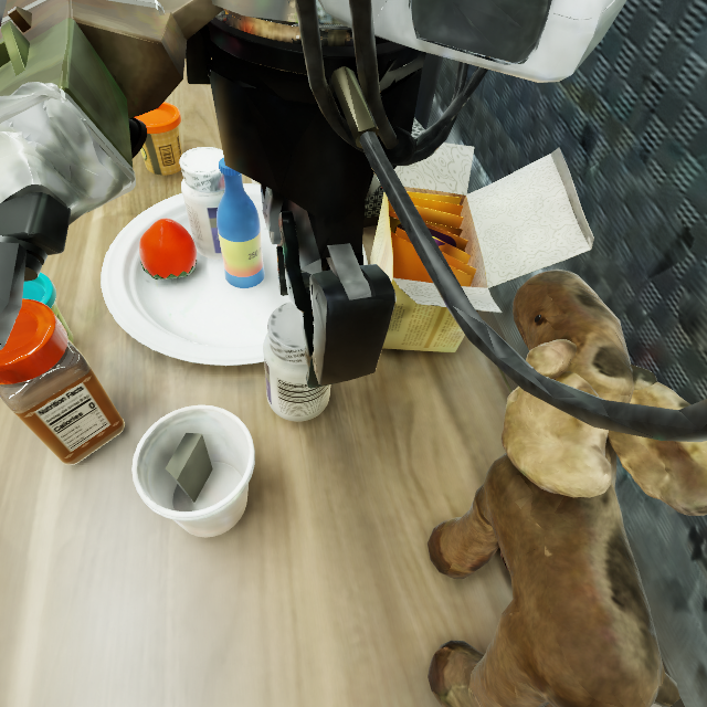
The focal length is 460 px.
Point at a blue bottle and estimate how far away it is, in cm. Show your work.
Pixel: (244, 239)
Edge pixels: (216, 224), (259, 221)
Apparent size = √((259 - 216)² + (224 - 221)²) = 43 px
Physical size ≈ 3.2 cm
Distance = focal length × physical size / apparent size = 460 × 3.2 / 43 = 34.2 cm
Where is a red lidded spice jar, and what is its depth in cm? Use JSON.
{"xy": [69, 401], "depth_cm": 25.9}
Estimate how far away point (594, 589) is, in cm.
17.0
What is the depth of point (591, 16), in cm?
9.7
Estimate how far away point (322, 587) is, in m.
0.271
